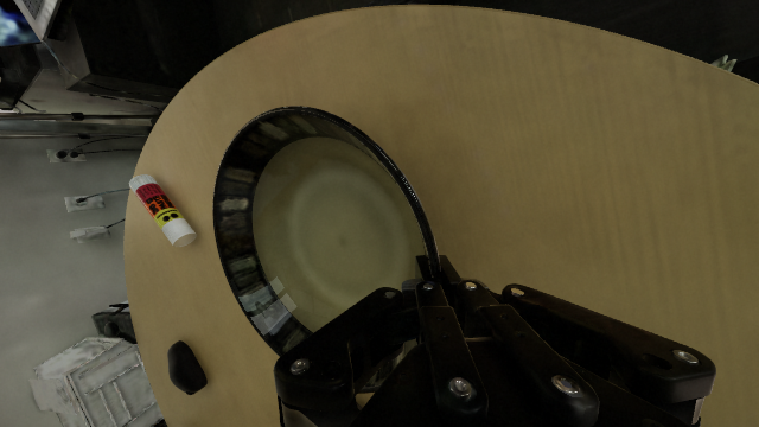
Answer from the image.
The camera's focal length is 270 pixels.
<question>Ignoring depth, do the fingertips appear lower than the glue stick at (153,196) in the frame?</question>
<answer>yes</answer>
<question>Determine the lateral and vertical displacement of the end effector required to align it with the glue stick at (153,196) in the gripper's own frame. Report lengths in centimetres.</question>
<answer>left: 33.9 and up: 1.2</answer>
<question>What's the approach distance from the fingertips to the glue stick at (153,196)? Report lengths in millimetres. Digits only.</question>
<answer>212</answer>
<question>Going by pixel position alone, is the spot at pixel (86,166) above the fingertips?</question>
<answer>yes</answer>
